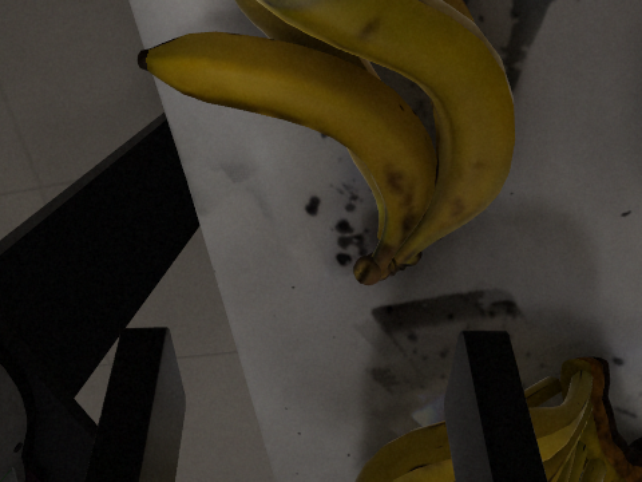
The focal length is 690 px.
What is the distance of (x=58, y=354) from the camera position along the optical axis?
58.9 centimetres

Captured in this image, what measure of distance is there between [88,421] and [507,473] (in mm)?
484

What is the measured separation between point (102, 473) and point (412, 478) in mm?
300

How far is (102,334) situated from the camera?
647 mm

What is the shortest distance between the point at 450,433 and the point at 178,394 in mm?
44

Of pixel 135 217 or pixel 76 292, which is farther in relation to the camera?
pixel 135 217

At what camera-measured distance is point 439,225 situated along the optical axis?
374 mm

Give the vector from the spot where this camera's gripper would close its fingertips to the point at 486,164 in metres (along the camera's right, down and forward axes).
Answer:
(0.081, -0.056, 0.228)

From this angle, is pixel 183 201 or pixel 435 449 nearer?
pixel 435 449

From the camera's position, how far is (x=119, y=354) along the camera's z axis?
0.10m

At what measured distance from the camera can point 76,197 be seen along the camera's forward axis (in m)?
0.70

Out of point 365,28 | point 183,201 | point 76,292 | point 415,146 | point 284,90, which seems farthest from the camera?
point 183,201

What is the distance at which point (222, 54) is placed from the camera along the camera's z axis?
311 millimetres

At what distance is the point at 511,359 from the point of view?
3.85 inches

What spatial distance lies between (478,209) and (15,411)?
0.35 m

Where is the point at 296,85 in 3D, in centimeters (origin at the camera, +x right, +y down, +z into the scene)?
(-1.1, -7.0, 31.1)

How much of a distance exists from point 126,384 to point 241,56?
0.24 metres

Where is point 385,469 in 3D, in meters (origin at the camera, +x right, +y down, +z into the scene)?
(0.035, 0.122, 0.369)

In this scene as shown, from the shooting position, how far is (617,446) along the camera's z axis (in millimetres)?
414

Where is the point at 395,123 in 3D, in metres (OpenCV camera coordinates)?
(0.035, -0.056, 0.329)

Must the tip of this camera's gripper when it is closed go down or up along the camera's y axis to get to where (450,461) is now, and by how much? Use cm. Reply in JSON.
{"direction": "down", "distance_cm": 9.2}

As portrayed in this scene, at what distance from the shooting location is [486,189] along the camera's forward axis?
0.35m

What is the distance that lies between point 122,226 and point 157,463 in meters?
0.68

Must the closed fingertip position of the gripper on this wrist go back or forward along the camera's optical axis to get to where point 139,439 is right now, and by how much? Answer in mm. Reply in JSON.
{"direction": "back", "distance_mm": 22}

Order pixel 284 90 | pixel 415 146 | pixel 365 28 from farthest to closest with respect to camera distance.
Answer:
pixel 415 146 → pixel 284 90 → pixel 365 28

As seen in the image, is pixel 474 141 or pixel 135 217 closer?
pixel 474 141

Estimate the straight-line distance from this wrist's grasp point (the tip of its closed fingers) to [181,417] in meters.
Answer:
0.02
